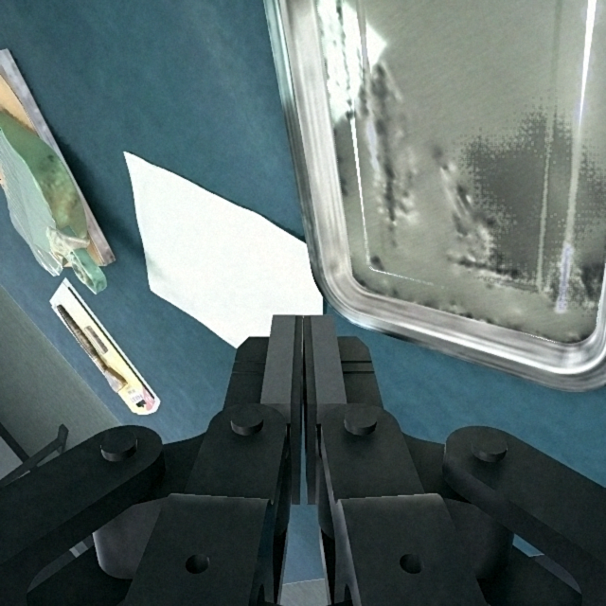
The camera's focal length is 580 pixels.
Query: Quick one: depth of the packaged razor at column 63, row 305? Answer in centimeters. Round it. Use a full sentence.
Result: Measured from the camera, the packaged razor at column 63, row 305 is 74 cm away.
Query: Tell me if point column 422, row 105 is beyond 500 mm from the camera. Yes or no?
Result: no
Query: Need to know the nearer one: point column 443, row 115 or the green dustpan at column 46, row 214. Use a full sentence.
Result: Comparing how far point column 443, row 115 and the green dustpan at column 46, row 214 are from the camera, the nearer is point column 443, row 115.
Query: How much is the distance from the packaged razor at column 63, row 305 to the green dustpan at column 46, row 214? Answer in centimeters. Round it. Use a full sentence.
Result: As the crow flies, the packaged razor at column 63, row 305 to the green dustpan at column 46, row 214 is 25 cm.
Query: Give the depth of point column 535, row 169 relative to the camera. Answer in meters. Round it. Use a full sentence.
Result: From the lens, point column 535, row 169 is about 0.26 m away.
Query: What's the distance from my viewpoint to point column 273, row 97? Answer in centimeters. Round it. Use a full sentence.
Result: The distance between the lens and point column 273, row 97 is 34 cm.
